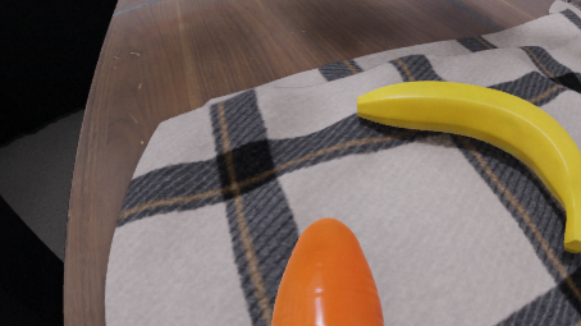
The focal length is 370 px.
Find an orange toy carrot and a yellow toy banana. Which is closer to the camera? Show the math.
Orange toy carrot: pixel (320, 301), depth ≈ 10.5 cm
Yellow toy banana: pixel (529, 128), depth ≈ 20.7 cm
Depths: 10.5 < 20.7
Answer: orange toy carrot
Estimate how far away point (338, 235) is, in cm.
12.7
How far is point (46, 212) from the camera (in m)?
1.283
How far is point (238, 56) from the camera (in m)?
0.337
